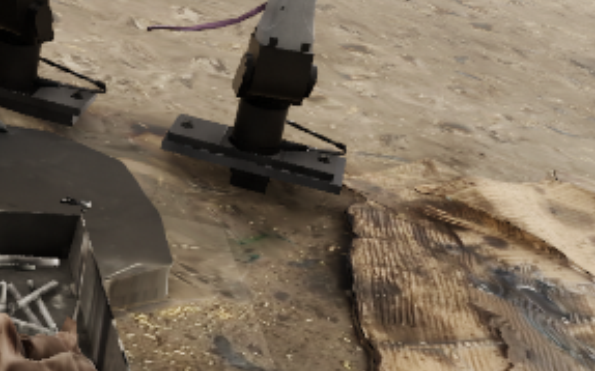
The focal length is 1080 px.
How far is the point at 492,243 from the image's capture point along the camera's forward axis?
4.327ft

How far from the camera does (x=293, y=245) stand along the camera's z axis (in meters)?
1.250

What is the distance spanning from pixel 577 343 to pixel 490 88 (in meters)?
0.901

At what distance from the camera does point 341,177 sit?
1331 millimetres

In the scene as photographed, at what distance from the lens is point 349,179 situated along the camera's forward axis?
4.721 ft

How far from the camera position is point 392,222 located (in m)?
1.327

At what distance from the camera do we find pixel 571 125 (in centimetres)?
188.8

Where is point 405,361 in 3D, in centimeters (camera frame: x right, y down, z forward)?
(10.1, 16.6, 104.0)

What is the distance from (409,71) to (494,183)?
60.4cm

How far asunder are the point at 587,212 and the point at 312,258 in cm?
41.6

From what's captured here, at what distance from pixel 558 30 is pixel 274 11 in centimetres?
148.5

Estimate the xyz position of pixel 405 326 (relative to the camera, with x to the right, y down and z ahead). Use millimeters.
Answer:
(109, 142, 1113)

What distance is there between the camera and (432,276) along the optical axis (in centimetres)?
121.0

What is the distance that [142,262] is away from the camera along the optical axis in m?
1.023

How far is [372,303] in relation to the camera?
1137 millimetres

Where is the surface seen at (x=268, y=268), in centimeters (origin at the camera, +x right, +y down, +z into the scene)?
(-3.2, 9.0, 117.8)

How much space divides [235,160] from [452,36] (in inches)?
42.93
